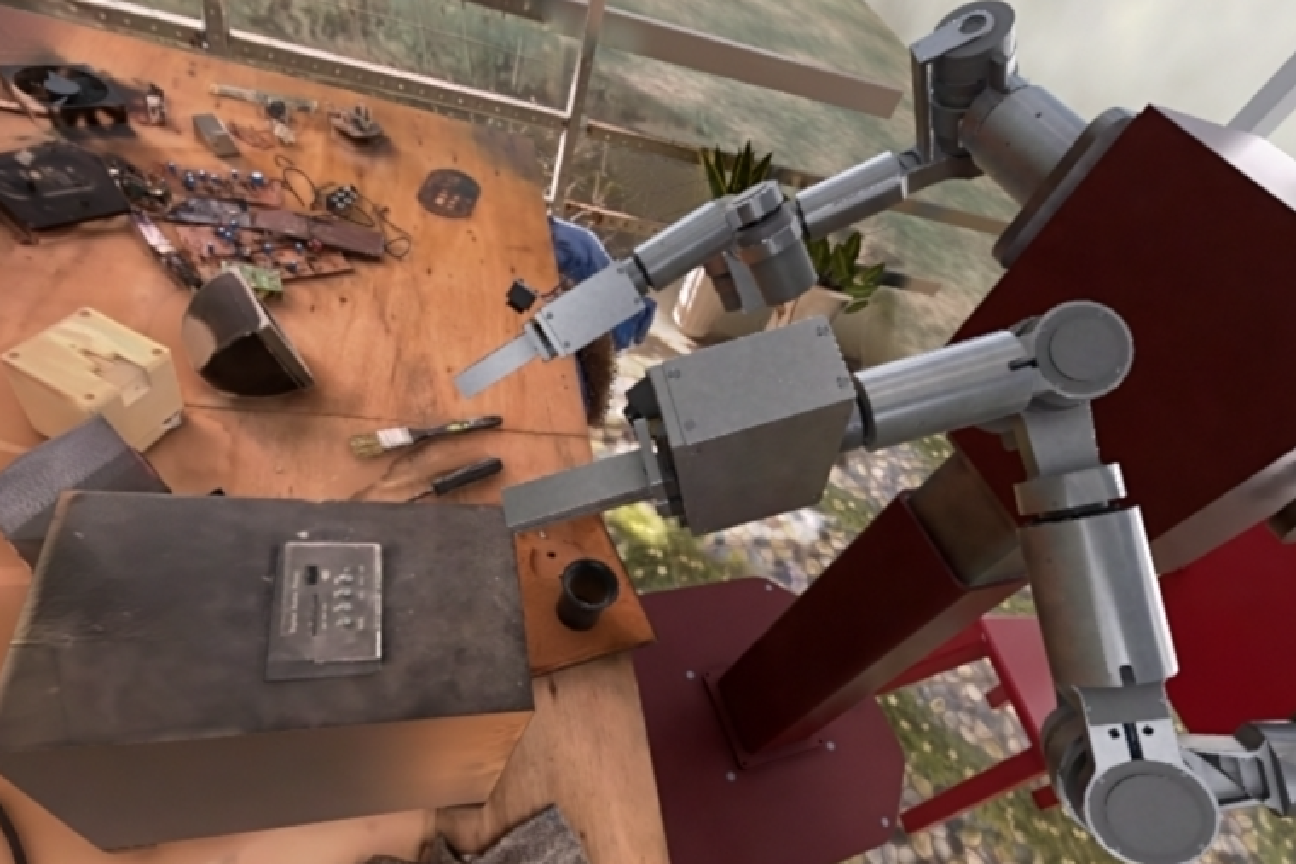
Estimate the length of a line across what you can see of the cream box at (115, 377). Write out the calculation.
Real size ≈ 14.4 cm
Edge pixels: (32, 425), (168, 348)
Apparent size = sqrt((168 - 32)^2 + (425 - 348)^2) = 156 px
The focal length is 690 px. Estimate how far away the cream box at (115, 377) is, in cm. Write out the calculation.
Depth = focal length * real size / apparent size = 690 * 14.4 / 156 = 63.7 cm
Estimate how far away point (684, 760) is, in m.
1.087
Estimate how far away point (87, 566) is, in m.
0.368
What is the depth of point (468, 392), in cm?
61.8
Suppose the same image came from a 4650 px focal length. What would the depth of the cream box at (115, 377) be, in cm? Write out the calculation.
Depth = focal length * real size / apparent size = 4650 * 14.4 / 156 = 429.2 cm
